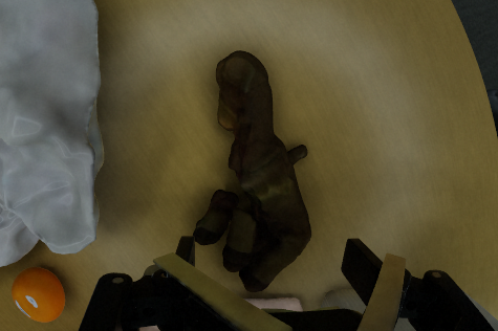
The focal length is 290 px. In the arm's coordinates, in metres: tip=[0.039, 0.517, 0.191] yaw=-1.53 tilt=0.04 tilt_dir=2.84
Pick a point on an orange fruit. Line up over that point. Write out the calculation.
Orange fruit: pixel (42, 303)
Spot straight below the gripper: (254, 193)
Gap right in the picture ≈ -0.244 m
Gap up in the picture ≈ -0.144 m
Picture right, in the arm's axes = (cos(yaw), sin(yaw)) = (cos(-1.53), sin(-1.53)) = (0.041, -0.999)
Picture up, in the arm's axes = (-sin(yaw), cos(yaw)) = (0.999, 0.041)
Move = gap right * picture right + gap up * picture up = -0.244 * (0.041, -0.999) + (-0.144) * (0.999, 0.041) = (-0.154, 0.238) m
New position = tip + move = (0.039, 0.517) + (-0.154, 0.238) = (-0.115, 0.755) m
Length of the move = sqrt((-0.154)^2 + 0.238^2) = 0.283 m
Lined up before moving (within 0.02 m)? 0.283 >= 0.02, so no
